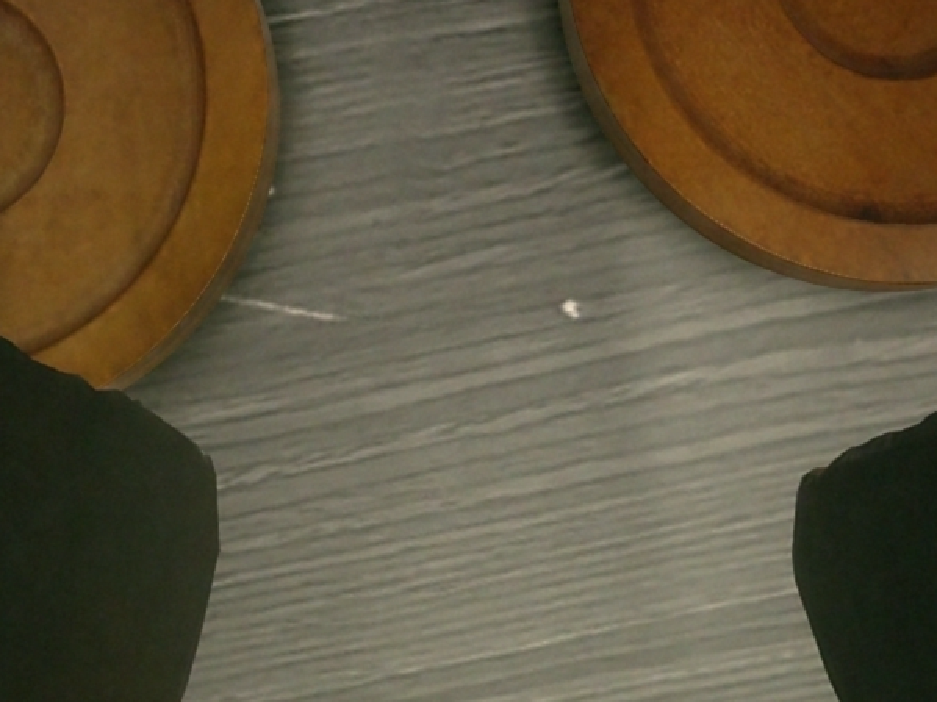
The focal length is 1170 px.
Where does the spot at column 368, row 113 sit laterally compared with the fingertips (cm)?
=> left by 1.8 cm
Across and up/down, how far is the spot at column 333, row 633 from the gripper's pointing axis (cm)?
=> left by 2.4 cm and down by 7.8 cm
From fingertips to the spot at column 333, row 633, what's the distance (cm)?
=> 9.9 cm
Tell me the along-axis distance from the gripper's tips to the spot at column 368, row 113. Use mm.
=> 103 mm
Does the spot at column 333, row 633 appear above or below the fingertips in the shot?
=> below
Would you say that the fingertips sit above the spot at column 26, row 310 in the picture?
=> no
